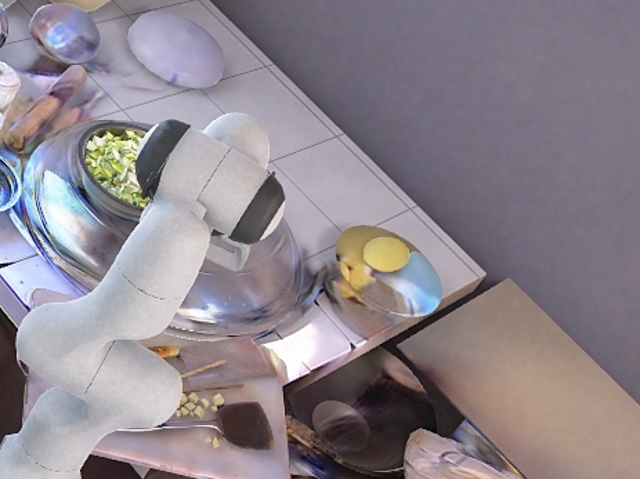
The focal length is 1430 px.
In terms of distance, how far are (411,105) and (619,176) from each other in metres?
0.541

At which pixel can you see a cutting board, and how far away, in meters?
(154, 453), 2.466 meters

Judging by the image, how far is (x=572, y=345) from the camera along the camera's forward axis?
3285 millimetres

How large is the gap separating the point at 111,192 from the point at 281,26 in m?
1.017

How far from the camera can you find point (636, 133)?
307.8cm

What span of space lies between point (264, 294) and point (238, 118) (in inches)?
32.74

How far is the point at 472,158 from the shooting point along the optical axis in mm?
3338

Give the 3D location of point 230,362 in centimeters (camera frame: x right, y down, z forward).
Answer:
(-17.0, 23.3, 270.6)

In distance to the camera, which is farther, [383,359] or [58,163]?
[383,359]

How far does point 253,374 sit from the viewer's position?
271.3cm

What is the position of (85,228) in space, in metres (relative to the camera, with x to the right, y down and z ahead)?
(-0.445, -0.021, 2.709)

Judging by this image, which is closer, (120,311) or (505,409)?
(120,311)

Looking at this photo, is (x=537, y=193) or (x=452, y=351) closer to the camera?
(x=452, y=351)

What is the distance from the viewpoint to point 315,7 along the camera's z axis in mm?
3482

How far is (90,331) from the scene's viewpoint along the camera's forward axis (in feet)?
6.539

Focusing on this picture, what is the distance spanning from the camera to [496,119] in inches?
128.77

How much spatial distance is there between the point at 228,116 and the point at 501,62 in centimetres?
130.9

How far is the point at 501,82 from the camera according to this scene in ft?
10.623
